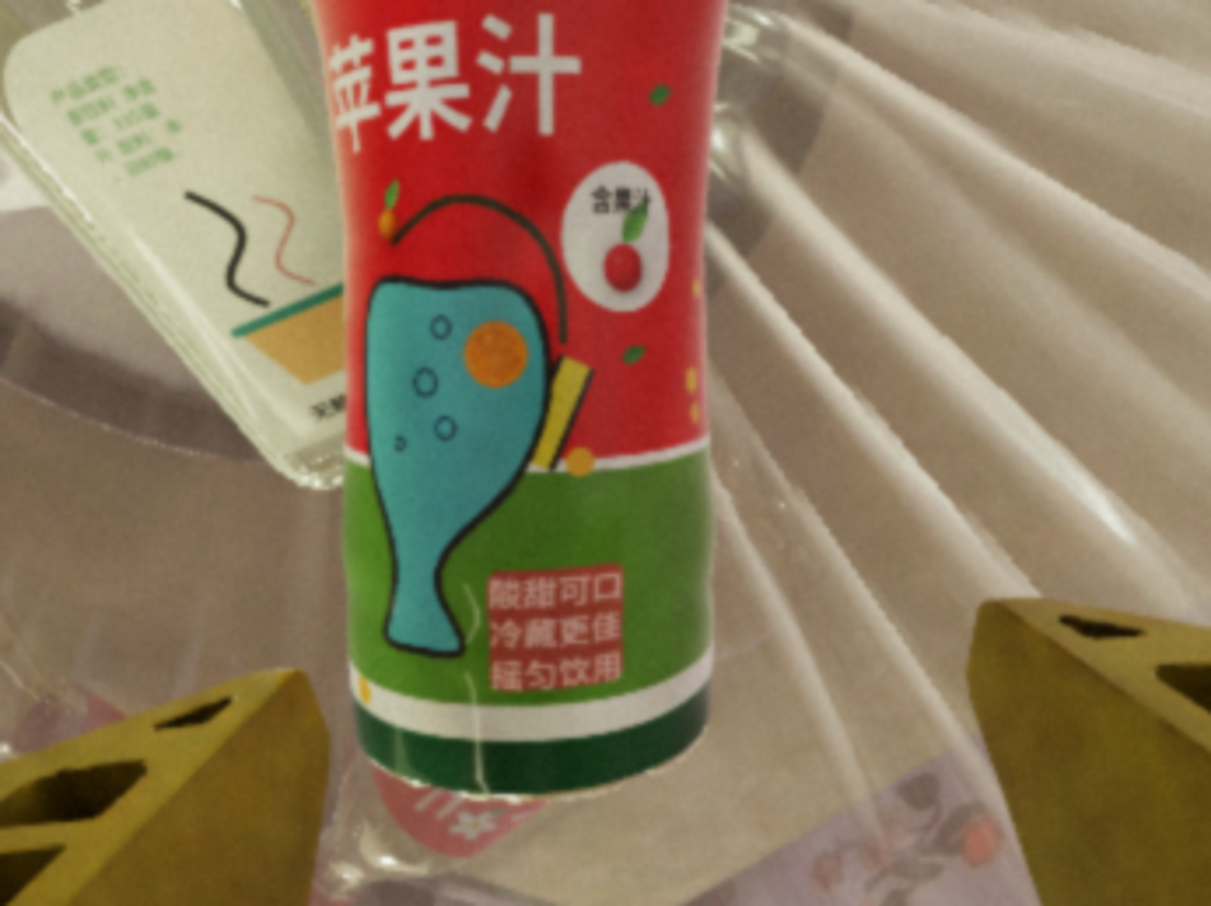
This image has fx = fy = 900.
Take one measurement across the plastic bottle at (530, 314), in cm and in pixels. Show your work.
Physical size ≈ 5.2 cm
Endpoints: (343, 314), (703, 314)
Size in the image = 703 − 343 = 360 px
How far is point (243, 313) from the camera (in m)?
0.16
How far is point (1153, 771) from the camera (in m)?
0.07
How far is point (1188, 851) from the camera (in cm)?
6.5
